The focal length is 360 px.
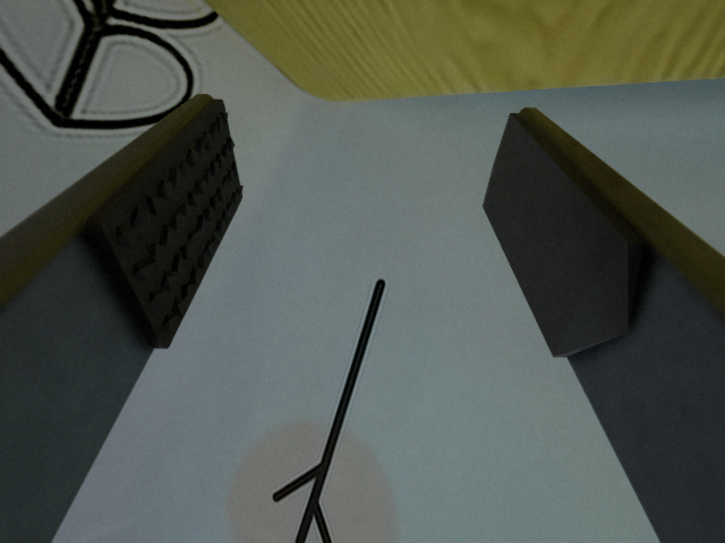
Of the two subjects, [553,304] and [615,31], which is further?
[615,31]

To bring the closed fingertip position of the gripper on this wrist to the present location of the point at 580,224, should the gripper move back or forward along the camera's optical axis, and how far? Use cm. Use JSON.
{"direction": "back", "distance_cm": 3.4}

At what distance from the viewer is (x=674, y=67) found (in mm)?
142

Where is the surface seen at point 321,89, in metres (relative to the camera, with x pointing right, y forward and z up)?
(-0.027, 0.240, 0.121)

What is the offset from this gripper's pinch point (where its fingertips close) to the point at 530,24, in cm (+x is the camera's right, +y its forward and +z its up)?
(6.5, 5.3, 6.9)

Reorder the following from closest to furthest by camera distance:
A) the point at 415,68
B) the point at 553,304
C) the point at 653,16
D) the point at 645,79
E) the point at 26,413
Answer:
the point at 26,413, the point at 553,304, the point at 653,16, the point at 645,79, the point at 415,68

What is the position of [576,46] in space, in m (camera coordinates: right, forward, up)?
(0.086, 0.146, 0.090)

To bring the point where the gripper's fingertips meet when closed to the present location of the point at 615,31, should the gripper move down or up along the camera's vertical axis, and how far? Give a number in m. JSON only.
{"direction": "up", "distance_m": 0.061}

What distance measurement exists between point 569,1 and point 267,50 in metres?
0.158

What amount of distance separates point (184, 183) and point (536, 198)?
2.51 inches

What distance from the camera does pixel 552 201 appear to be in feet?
0.204

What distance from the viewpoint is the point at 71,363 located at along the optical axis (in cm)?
4.2

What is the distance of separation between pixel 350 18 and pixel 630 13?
0.110 meters

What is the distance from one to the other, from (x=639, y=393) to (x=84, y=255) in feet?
0.229

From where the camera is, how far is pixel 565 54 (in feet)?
0.497

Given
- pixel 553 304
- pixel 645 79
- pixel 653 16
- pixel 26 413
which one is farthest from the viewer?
pixel 645 79

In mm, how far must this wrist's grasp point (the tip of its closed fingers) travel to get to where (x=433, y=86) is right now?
139

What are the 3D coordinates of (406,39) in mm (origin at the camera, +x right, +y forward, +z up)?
(20, 170, 109)

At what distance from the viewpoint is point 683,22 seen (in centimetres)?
12.3

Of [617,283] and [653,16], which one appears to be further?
[653,16]

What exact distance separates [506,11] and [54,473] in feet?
0.594

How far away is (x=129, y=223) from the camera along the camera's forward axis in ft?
0.158

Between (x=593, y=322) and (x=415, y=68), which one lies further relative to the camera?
(x=415, y=68)

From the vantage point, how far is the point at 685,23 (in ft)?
0.404

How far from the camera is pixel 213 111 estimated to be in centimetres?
7.5

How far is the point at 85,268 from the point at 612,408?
0.231ft

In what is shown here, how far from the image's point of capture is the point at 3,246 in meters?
0.038
